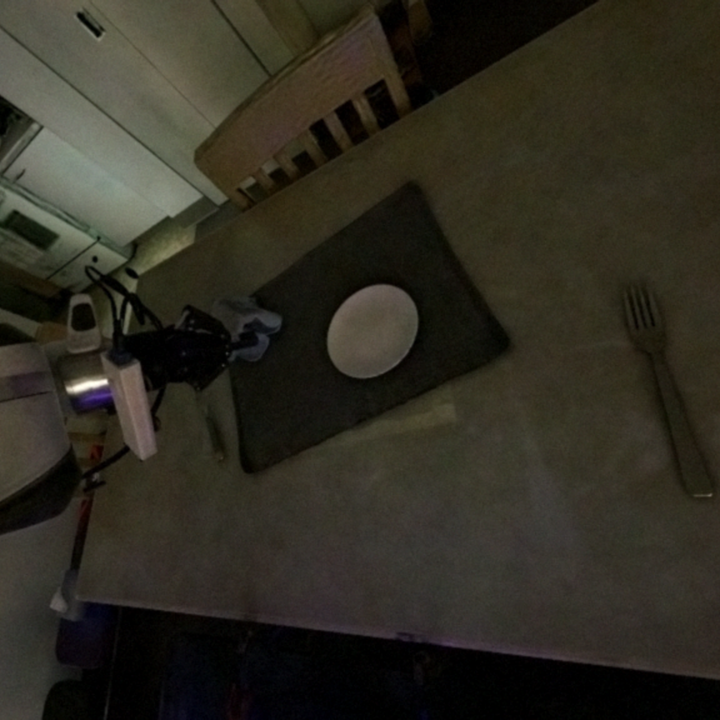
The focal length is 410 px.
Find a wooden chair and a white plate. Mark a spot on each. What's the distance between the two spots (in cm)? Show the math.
Wooden chair: pixel (330, 61), depth ~ 70.6 cm
White plate: pixel (378, 330), depth ~ 56.6 cm
Gap in the image plane ~ 47.9 cm
Depth gap = 70.6 - 56.6 = 14.0 cm
Straight-line distance = sqrt(gap in the image plane**2 + depth gap**2) = sqrt(47.9**2 + 14.0**2) = 49.9 cm
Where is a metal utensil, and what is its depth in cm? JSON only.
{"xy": [654, 343], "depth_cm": 38.7}
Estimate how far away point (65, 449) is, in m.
0.37
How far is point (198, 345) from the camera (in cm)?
51.0
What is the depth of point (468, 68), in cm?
168.6
